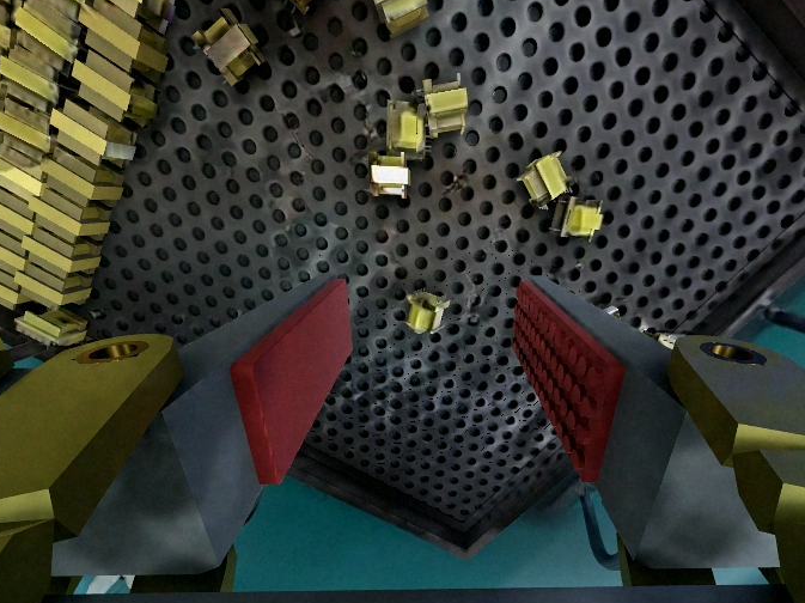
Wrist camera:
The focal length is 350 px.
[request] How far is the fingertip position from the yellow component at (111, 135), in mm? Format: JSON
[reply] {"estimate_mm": 138}
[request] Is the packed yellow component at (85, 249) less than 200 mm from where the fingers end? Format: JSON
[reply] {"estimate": true}
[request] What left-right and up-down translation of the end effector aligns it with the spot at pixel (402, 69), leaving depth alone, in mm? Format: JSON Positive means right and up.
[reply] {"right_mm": -10, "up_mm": 74}
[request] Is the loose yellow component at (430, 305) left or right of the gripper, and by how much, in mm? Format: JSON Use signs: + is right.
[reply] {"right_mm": -1}
